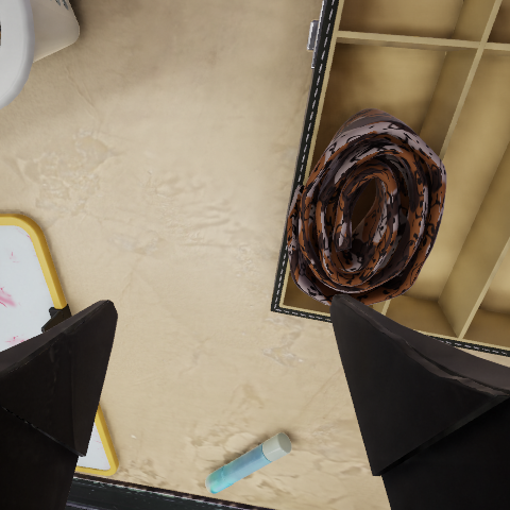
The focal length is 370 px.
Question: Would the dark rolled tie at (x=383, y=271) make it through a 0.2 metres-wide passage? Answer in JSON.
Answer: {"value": true}

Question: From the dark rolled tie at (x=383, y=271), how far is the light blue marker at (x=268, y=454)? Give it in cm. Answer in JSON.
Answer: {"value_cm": 27}

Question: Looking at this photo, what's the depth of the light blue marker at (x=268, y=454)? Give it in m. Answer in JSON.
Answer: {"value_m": 0.37}

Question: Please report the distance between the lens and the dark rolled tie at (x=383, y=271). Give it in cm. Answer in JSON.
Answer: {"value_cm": 20}

